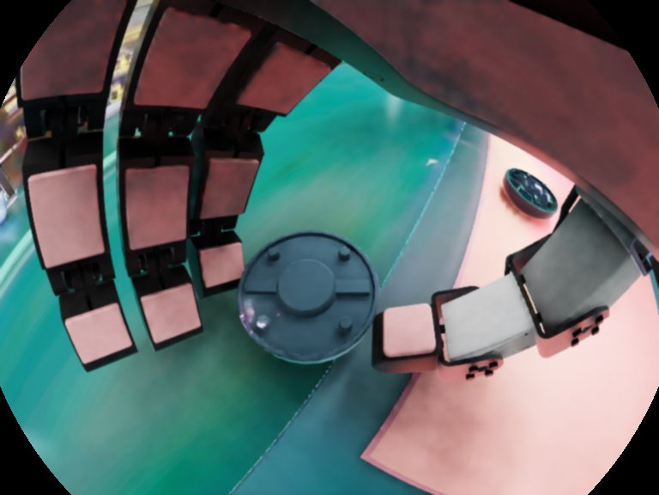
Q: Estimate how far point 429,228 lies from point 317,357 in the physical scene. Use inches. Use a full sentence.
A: The Euclidean distance from point 317,357 to point 429,228 measures 5.2in.
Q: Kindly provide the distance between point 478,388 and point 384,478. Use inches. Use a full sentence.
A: The vector from point 478,388 to point 384,478 has a length of 2.7in.
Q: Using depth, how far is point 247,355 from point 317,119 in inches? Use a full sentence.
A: distance from point 247,355 to point 317,119 is roughly 11.8in
